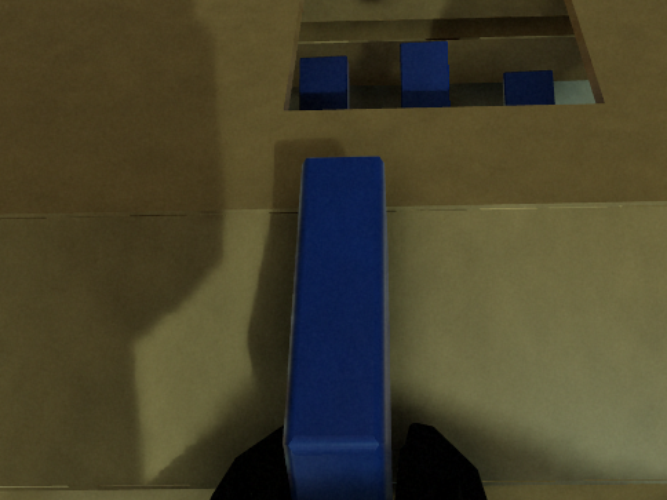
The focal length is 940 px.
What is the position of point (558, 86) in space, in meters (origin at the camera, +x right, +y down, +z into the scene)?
(0.055, -0.040, 0.226)

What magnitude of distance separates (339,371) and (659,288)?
0.138 ft

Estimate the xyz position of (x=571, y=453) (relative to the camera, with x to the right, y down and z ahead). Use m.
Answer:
(0.025, 0.021, 0.098)

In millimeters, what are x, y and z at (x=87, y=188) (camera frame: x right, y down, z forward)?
(-28, -7, 108)

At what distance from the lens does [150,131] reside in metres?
0.115

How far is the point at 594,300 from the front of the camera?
0.100 metres

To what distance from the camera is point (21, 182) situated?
109 millimetres

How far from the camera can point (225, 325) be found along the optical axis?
10.2 centimetres

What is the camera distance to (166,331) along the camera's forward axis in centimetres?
10.3

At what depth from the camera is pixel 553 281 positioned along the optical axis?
0.100 meters

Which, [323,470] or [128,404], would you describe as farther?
[128,404]

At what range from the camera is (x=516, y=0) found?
7.88 inches

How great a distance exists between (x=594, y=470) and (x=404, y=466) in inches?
0.89

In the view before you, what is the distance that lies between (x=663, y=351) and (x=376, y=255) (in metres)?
0.036

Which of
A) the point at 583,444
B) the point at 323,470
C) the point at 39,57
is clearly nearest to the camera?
the point at 323,470

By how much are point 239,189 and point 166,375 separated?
0.022 metres

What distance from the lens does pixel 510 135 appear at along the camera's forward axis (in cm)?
11.0

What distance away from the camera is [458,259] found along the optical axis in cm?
10.1

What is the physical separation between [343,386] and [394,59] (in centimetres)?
15.2

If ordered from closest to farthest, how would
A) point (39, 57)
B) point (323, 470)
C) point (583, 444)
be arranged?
point (323, 470)
point (583, 444)
point (39, 57)

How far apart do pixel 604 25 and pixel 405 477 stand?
7.3 cm

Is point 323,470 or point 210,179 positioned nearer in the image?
point 323,470

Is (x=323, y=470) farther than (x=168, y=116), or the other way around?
(x=168, y=116)
